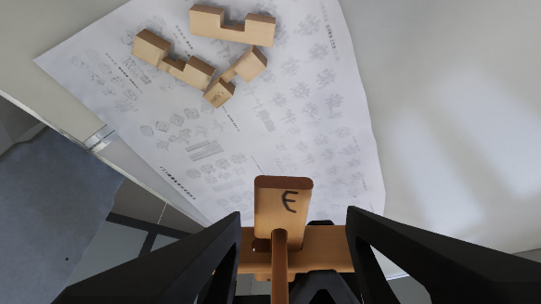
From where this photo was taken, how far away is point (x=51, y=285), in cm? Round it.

38 centimetres

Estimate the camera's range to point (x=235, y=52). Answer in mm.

245 millimetres

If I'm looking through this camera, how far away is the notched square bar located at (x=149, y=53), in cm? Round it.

23 centimetres

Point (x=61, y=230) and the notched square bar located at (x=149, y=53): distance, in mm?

367 millimetres

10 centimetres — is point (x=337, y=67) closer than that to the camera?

no

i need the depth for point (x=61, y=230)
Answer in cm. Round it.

42 centimetres

